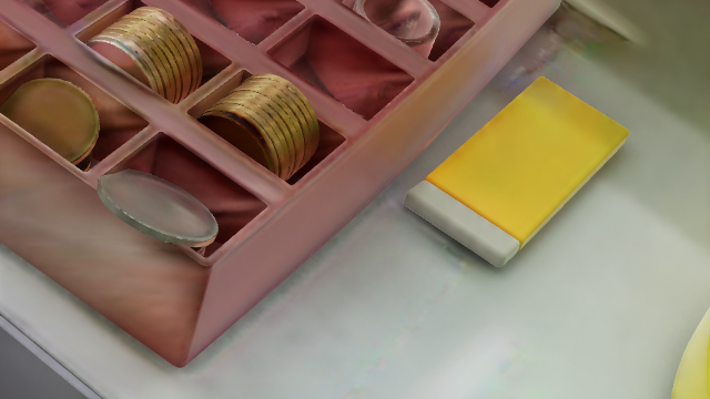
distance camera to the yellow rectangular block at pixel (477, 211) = 0.387 m
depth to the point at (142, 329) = 0.342 m
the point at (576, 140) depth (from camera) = 0.412 m
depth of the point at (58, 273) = 0.347 m
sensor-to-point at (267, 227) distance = 0.339 m
